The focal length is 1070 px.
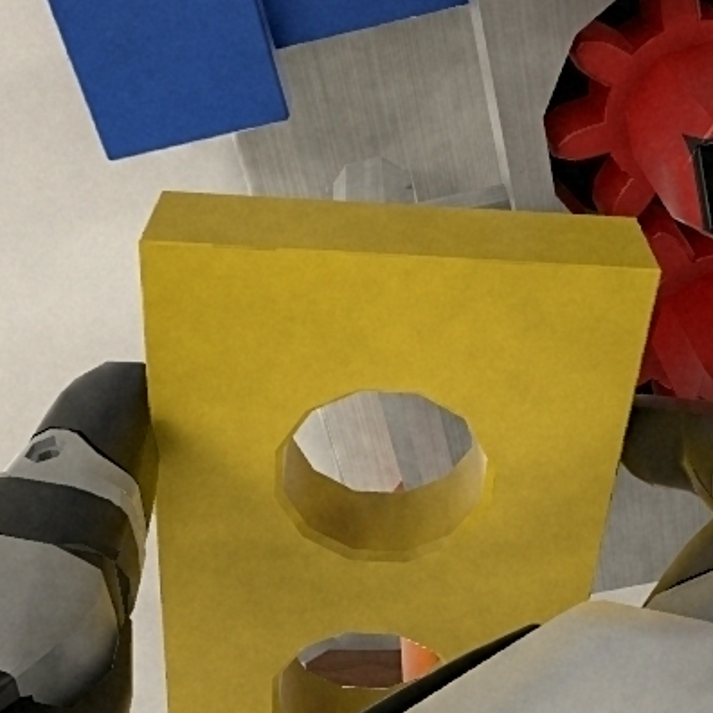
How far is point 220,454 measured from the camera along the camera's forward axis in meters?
0.133

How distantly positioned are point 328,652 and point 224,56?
0.693 ft

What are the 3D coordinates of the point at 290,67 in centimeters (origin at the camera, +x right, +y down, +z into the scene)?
(-1.5, -6.6, 24.3)

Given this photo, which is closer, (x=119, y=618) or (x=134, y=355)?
(x=119, y=618)

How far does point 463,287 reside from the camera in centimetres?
11.9

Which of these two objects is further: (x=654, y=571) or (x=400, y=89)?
(x=400, y=89)

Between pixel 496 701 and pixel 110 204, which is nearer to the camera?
pixel 496 701

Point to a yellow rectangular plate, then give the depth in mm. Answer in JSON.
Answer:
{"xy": [299, 314], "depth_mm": 121}

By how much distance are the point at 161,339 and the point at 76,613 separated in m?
0.037

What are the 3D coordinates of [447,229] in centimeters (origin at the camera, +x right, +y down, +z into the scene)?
(1.1, -1.5, 12.3)

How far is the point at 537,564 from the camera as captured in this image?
141 millimetres

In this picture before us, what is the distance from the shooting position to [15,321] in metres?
0.291

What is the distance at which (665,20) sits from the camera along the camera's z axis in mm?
162

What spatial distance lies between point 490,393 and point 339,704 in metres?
0.070

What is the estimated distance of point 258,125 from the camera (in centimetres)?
19.8

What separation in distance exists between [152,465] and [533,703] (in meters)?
0.074

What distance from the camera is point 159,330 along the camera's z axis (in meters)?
0.123

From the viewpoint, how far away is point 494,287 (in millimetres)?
119
